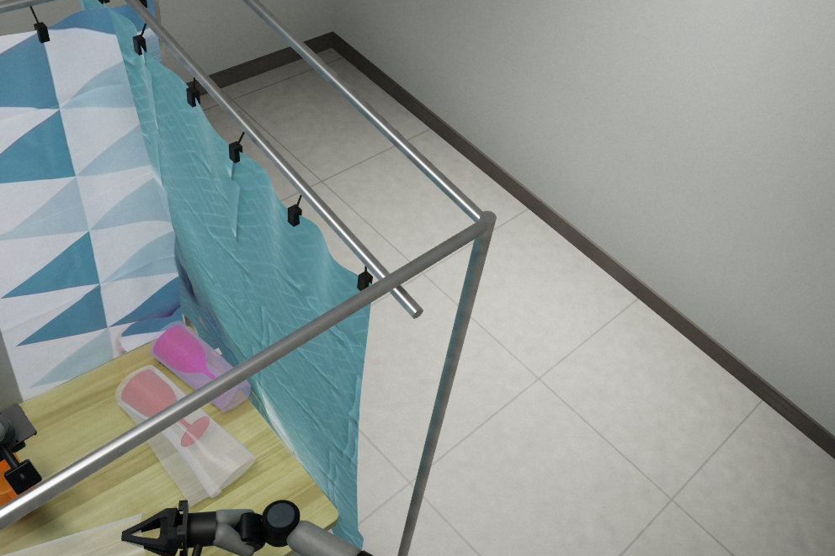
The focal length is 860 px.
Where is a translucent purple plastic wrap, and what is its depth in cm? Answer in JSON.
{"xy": [176, 352], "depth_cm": 184.8}
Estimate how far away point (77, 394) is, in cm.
182.2
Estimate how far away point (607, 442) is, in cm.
289.8
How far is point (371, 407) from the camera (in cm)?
279.4
